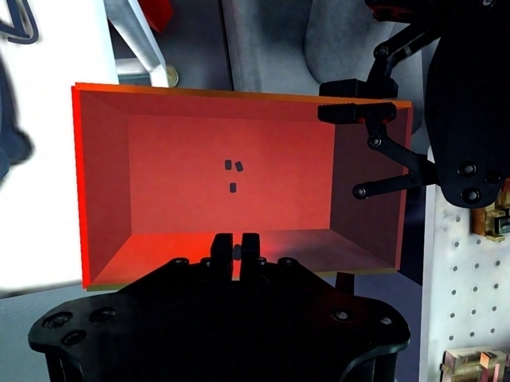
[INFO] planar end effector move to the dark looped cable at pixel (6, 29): 17.5 centimetres to the left; 12.5 centimetres up
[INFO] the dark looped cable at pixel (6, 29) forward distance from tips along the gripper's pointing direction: 11.0 centimetres
